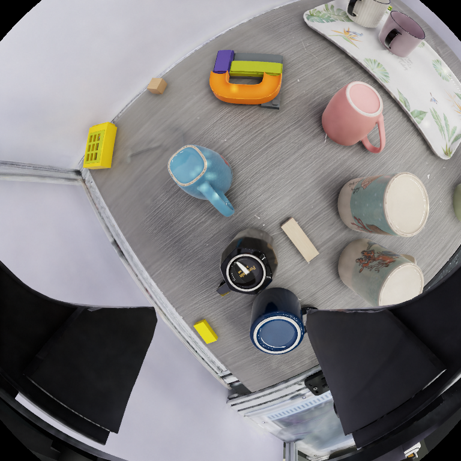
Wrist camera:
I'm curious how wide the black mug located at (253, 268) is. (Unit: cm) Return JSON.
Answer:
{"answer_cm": 7.4}
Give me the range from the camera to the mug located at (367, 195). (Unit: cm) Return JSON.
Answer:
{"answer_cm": 21.4}
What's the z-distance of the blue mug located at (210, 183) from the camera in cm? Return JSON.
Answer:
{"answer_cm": 27.0}
